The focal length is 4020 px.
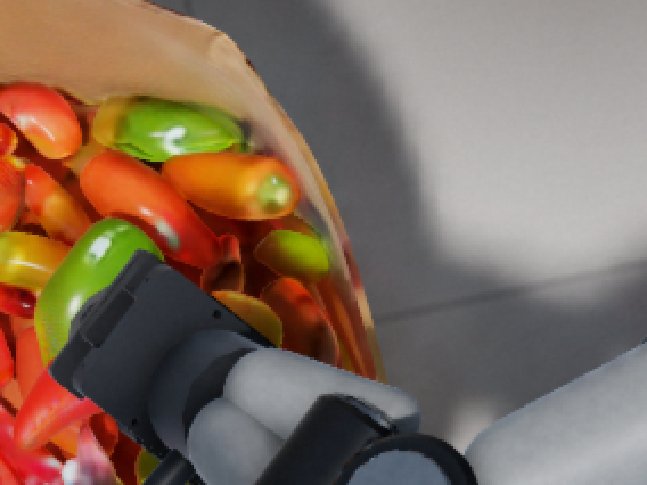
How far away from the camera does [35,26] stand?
6.146 ft

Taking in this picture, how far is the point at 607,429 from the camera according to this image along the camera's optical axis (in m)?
1.518

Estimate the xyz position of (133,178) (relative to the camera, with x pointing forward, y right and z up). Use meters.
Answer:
(1.917, -0.091, 0.030)

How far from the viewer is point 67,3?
1836 mm

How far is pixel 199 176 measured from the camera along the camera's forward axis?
1.914 meters

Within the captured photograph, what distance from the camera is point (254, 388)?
1.625 m

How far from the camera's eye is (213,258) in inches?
75.68

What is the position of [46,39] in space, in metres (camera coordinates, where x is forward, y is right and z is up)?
(1.892, -0.130, 0.095)

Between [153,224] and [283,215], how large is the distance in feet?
0.205

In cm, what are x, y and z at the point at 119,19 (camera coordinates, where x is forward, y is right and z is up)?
(183.8, -9.3, 10.2)

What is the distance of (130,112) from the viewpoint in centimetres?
195.7

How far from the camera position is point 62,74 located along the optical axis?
194.2 cm

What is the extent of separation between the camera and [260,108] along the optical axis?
5.991 feet
